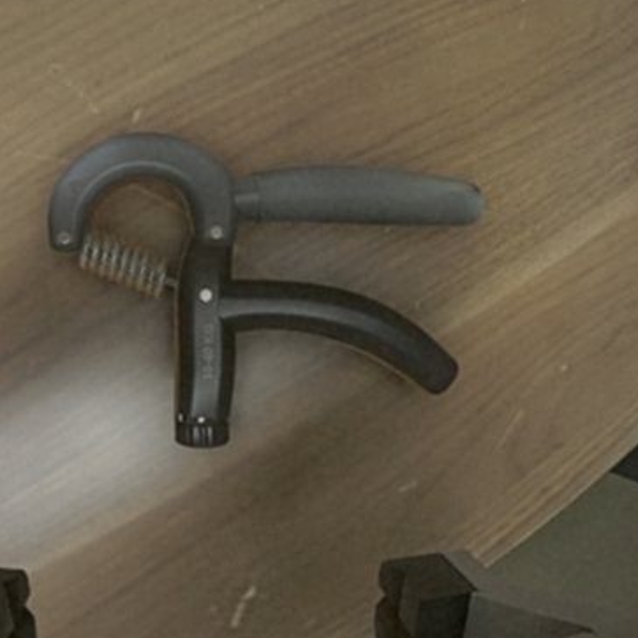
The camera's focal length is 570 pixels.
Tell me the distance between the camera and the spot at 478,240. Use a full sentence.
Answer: Relative to the camera, the spot at 478,240 sits at a depth of 232 mm.
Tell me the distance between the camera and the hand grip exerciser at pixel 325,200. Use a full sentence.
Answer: Relative to the camera, the hand grip exerciser at pixel 325,200 sits at a depth of 191 mm.
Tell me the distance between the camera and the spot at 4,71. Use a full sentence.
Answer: Relative to the camera, the spot at 4,71 sits at a depth of 179 mm.
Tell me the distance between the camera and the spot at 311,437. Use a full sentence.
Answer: Relative to the camera, the spot at 311,437 sits at a depth of 214 mm.
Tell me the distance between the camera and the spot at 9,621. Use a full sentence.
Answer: Relative to the camera, the spot at 9,621 sits at a depth of 64 mm.
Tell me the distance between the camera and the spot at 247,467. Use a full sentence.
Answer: Relative to the camera, the spot at 247,467 sits at a depth of 207 mm.
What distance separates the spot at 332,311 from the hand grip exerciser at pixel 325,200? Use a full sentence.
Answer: Taking depth into account, the spot at 332,311 and the hand grip exerciser at pixel 325,200 are 38 mm apart.
